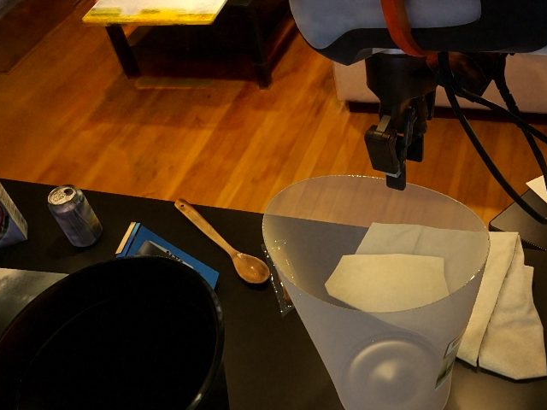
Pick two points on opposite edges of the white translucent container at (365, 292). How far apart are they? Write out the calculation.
Actual size ≈ 19.9 cm
Endpoints: (287, 292), (478, 292)
Size in pixels = 478 - 287 = 191 px
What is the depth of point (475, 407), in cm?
85.4
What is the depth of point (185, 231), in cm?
119.8
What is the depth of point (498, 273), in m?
0.971
